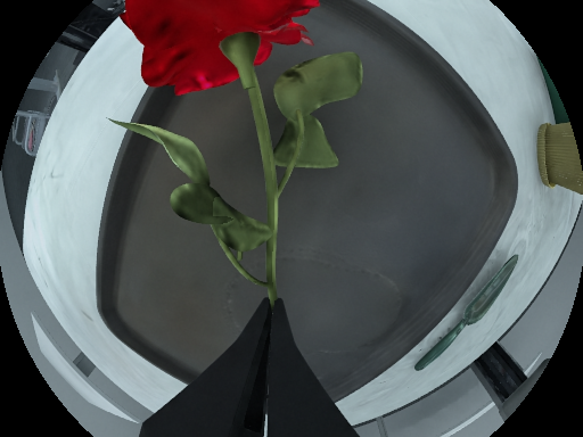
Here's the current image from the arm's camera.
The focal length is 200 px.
Query: Nearer to camera: the red flower located at 215,55, or the green trowel located at 479,311?
1. the red flower 2. the green trowel
Result: 1. the red flower
Query: I'd like to know the distance between the green trowel located at 479,311 and the red flower located at 215,55.
1. 1.923 metres 2. 0.588 metres 3. 0.325 metres 4. 1.063 metres
Result: 3. 0.325 metres
Query: What depth would a depth sensor at the camera report for the point at 264,360?
1. 0.138 metres 2. 0.071 metres
Result: 2. 0.071 metres
Query: Estimate the real-world distance between the point at 264,360 and the point at 336,29.
1. 0.200 metres 2. 0.376 metres 3. 0.707 metres 4. 0.107 metres
Result: 1. 0.200 metres
Query: How far into the scene is the point at 293,272, counting from the camera?
1. 0.300 metres 2. 0.638 metres 3. 0.066 metres 4. 0.141 metres
Result: 4. 0.141 metres
Query: Depth comparison between the point at 336,29 and the point at 115,262: which is farther?
1. the point at 115,262 2. the point at 336,29
Result: 1. the point at 115,262
Query: What distance is there between the point at 342,282 and the point at 115,262?
1. 0.358 metres 2. 0.066 metres 3. 0.116 metres 4. 0.204 metres
Result: 4. 0.204 metres
Query: Where along the depth axis is the point at 346,279, counting from the camera?
1. 0.075 metres 2. 0.040 metres 3. 0.142 metres
Result: 3. 0.142 metres
